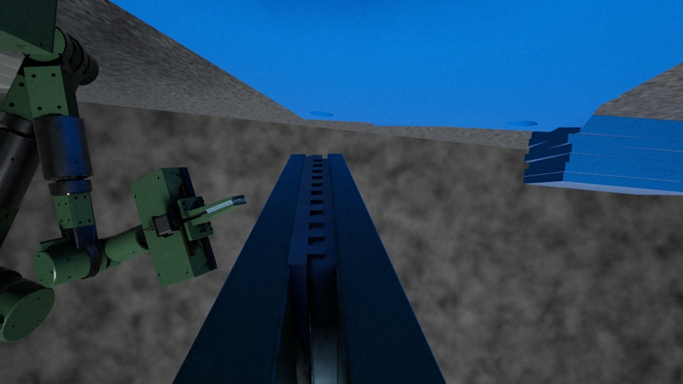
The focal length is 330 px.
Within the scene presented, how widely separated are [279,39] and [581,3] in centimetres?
21.4

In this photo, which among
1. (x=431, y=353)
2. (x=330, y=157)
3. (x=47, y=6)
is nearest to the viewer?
(x=431, y=353)

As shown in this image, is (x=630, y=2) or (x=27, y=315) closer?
(x=630, y=2)

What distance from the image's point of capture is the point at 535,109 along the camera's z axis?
0.413m

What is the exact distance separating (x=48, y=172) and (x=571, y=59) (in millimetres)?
647

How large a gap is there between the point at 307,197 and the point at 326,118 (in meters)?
0.567

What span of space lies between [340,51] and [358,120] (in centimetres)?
29.6

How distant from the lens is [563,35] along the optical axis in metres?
0.230

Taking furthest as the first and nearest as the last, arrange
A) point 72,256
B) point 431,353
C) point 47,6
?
point 72,256
point 47,6
point 431,353

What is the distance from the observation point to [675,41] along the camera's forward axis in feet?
0.731

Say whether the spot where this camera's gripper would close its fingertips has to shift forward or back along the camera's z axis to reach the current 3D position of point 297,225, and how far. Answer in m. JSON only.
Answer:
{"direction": "back", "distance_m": 0.039}

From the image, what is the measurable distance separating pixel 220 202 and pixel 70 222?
259 mm

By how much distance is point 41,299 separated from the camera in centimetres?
51.8

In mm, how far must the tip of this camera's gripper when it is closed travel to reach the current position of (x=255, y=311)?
55

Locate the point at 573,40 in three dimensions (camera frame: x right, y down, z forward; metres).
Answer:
(0.164, -0.107, 0.235)

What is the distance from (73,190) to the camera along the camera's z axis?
49.1 cm

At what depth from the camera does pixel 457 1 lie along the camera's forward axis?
0.203 meters

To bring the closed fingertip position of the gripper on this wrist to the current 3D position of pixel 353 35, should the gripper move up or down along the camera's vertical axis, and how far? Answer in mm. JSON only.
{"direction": "up", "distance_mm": 126}

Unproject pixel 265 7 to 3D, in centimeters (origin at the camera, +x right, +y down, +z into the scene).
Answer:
(-5.4, -13.0, 23.5)

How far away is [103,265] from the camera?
0.519 metres

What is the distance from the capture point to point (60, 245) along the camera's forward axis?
1.591 feet

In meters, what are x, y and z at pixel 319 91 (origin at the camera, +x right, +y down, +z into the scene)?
(-0.028, -0.131, 0.431)

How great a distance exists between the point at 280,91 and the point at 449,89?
222 millimetres

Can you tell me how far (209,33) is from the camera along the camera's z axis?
0.287 m

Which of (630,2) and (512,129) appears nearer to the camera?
(630,2)

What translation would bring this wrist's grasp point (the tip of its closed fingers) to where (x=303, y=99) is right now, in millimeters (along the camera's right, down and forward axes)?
(-49, -137, 402)

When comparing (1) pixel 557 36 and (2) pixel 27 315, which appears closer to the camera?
(1) pixel 557 36
